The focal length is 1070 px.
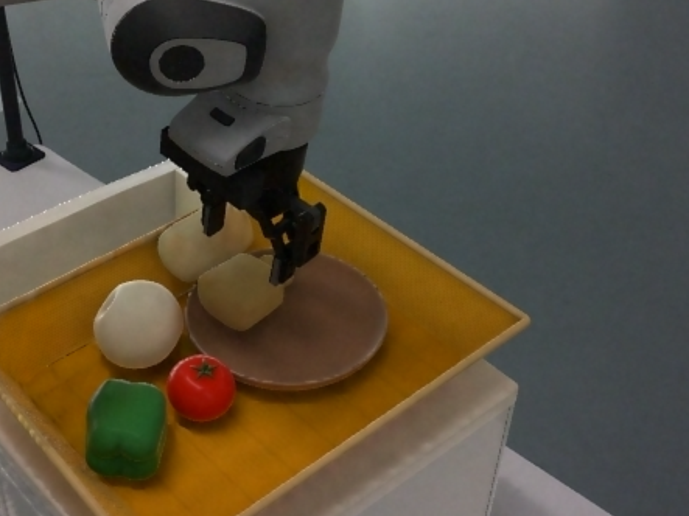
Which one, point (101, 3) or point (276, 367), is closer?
point (101, 3)

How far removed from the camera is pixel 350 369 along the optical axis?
98.8 centimetres

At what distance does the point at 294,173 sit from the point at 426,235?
6.843 feet

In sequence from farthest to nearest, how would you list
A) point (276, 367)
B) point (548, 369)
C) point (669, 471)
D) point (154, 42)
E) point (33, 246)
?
point (548, 369)
point (669, 471)
point (33, 246)
point (276, 367)
point (154, 42)

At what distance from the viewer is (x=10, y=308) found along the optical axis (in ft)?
3.20

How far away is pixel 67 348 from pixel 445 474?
14.95 inches

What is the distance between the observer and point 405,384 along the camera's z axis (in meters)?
1.02

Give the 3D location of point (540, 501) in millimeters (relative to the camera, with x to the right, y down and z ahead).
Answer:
(237, 295, 1335)

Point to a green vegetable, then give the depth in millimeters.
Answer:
[126, 443], 868 millimeters

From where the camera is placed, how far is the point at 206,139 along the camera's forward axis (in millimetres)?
811

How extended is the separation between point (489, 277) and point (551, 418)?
49.4 centimetres

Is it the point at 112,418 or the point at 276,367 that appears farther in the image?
the point at 276,367

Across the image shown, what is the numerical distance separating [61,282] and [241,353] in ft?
0.61

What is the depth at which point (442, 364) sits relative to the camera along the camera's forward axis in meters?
1.04

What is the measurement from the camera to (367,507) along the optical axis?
94.8 centimetres

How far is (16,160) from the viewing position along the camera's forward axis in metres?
1.81

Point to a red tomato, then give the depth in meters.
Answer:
(201,397), 0.929 meters

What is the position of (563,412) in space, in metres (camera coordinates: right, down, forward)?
(0.494, 0.349, 2.482)

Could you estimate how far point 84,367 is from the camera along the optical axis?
1006 mm
